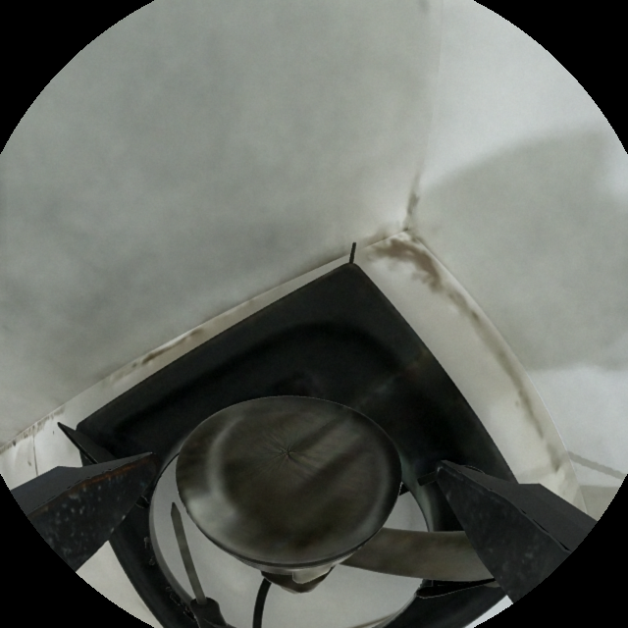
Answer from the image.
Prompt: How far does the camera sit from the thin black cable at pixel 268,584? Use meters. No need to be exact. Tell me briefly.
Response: The thin black cable at pixel 268,584 lies at roughly 0.06 m from the camera.

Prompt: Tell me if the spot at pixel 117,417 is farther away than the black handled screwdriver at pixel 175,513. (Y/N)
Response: Y.

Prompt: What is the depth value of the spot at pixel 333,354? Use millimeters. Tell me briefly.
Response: Relative to the camera, the spot at pixel 333,354 sits at a depth of 119 mm.

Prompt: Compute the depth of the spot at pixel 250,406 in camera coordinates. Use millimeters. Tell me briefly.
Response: From the viewpoint of this photo, the spot at pixel 250,406 is 91 mm away.

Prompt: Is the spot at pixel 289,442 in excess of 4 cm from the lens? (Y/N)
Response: Y.

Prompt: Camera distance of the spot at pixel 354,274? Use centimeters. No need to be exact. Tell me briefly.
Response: The distance from the camera to the spot at pixel 354,274 is 13 cm.

